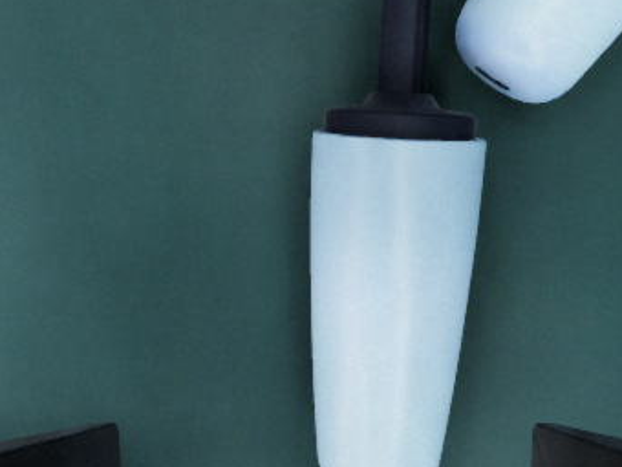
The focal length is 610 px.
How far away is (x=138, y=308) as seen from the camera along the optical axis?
175 millimetres

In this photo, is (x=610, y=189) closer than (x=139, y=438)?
Yes

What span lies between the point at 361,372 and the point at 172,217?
0.228ft

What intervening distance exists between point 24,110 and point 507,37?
0.414ft

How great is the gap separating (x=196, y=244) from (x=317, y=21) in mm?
68

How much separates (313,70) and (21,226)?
9.2 centimetres

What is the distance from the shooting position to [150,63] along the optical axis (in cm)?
16.3

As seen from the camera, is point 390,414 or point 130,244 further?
point 130,244

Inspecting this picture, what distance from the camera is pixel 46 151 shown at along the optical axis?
169 mm

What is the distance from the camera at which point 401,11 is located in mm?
130

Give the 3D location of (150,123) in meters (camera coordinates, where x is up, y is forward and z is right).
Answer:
(0.030, 0.166, -0.043)

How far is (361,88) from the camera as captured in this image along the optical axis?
16.0 centimetres

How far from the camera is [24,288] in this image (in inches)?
6.95

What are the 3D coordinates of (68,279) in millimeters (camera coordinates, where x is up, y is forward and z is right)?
(-13, 175, -67)

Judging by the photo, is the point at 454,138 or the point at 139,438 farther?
the point at 139,438

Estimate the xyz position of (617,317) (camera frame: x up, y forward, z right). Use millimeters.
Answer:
(-23, 164, 85)

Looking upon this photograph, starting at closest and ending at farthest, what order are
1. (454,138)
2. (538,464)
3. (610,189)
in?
1. (538,464)
2. (454,138)
3. (610,189)

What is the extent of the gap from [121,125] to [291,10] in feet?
0.18

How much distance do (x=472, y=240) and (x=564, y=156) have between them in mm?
45

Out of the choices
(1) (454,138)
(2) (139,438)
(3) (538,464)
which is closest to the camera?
(3) (538,464)

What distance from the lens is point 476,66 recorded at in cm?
13.6

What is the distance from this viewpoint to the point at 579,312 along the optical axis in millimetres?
165

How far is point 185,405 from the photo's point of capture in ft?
0.59
